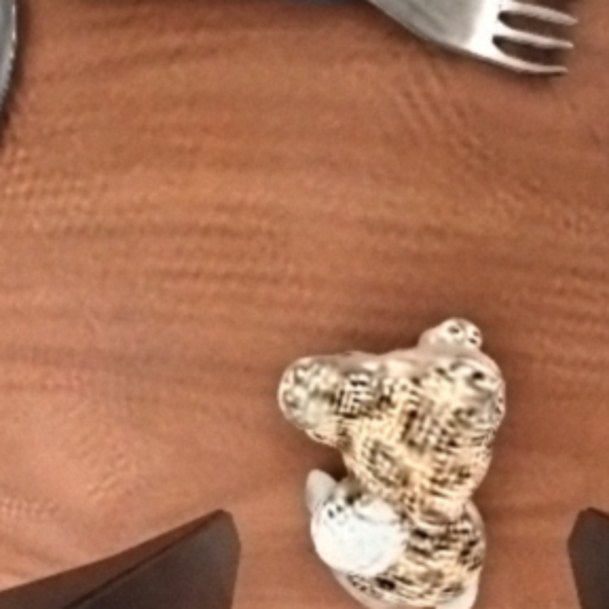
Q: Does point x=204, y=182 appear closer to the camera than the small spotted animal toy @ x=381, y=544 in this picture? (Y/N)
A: N.
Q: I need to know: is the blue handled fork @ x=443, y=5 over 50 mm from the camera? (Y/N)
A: Y.
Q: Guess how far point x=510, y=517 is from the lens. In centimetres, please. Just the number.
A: 14
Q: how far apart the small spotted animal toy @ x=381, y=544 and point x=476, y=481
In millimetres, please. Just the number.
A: 23
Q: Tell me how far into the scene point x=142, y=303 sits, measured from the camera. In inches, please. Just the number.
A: 6
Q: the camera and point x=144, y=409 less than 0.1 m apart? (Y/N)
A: N.
